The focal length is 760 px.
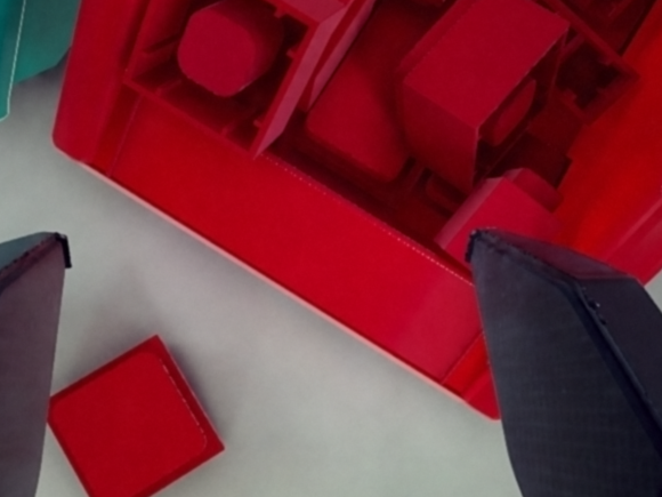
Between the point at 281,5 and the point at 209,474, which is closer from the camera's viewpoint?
the point at 281,5

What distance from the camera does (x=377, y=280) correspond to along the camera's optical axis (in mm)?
163

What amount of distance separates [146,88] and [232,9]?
2.3 cm

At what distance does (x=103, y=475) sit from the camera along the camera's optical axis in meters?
0.16

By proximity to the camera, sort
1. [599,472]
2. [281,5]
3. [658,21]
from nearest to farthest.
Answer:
[599,472]
[281,5]
[658,21]

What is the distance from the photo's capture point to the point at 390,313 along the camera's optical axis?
6.52 inches

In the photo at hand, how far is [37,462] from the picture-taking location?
0.273ft

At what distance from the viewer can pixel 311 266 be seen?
0.17m

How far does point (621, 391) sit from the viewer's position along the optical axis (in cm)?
6.7

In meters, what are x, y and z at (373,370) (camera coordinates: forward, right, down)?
(0.198, 0.011, 0.032)

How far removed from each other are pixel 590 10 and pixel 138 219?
12.7 centimetres

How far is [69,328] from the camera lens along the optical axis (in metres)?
0.19

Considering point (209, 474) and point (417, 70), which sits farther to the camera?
point (209, 474)

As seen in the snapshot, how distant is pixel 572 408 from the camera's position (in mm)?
76

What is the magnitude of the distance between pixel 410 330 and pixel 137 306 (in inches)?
2.86

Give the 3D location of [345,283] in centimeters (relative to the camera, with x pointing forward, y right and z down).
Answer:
(16.6, 0.3, 0.8)

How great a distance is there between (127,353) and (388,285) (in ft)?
0.20
